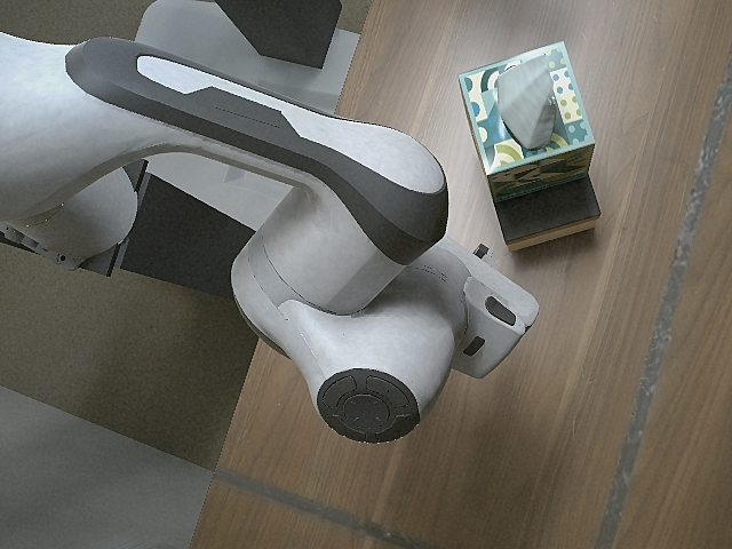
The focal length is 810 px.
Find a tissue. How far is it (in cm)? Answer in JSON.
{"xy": [527, 112], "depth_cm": 77.8}
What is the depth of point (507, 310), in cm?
66.6
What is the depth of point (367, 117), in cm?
107.0
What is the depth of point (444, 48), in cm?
106.1
